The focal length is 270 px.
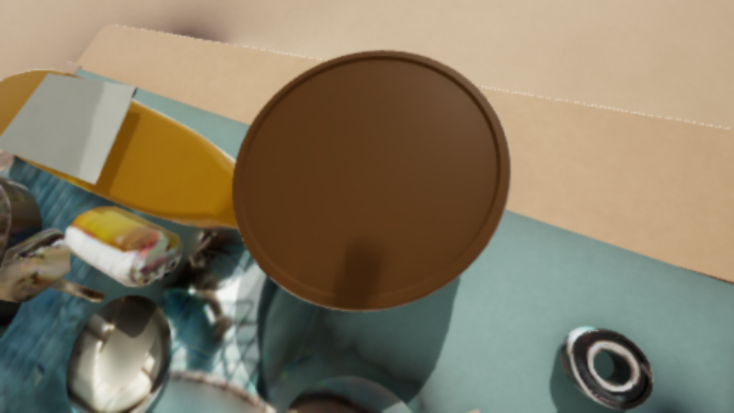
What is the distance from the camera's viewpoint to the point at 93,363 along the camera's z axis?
0.507 feet

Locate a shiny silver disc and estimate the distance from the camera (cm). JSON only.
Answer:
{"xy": [122, 339], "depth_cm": 15.6}

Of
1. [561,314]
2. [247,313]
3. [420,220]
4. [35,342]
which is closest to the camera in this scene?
[420,220]

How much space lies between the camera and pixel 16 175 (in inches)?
8.72

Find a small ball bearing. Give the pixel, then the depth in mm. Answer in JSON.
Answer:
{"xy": [574, 357], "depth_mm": 109}

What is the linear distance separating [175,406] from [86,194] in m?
0.166

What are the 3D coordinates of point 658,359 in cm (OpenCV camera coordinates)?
(12.1, 6.3, 11.3)

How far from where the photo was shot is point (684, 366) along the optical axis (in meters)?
0.111

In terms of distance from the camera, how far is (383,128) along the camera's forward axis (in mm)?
116

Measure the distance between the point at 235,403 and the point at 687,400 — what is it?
0.197 metres

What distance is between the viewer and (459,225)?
0.098 meters

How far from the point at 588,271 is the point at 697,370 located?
0.050 m

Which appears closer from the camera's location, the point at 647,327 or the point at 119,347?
the point at 647,327

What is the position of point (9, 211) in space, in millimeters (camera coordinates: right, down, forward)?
(-241, 3, 184)

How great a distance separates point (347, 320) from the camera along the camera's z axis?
0.140 m

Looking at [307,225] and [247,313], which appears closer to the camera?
[307,225]

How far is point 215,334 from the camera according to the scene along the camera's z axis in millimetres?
150

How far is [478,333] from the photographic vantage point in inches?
5.03

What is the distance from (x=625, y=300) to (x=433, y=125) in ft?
0.381

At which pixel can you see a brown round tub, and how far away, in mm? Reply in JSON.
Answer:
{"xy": [376, 208], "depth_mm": 106}

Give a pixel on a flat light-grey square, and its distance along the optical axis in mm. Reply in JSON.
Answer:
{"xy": [58, 125], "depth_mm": 163}
